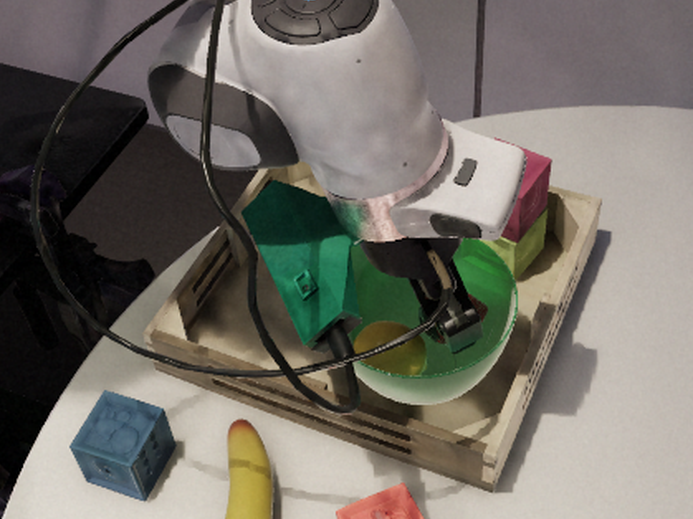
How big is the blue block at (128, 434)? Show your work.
Actual size: about 7.9 cm
Edges: (102, 487), (145, 401)
Size in pixels = sqrt((145 - 102)^2 + (487 - 401)^2) = 96 px
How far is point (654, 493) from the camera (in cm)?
75.4
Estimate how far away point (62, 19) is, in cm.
208.4
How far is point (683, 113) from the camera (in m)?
1.019
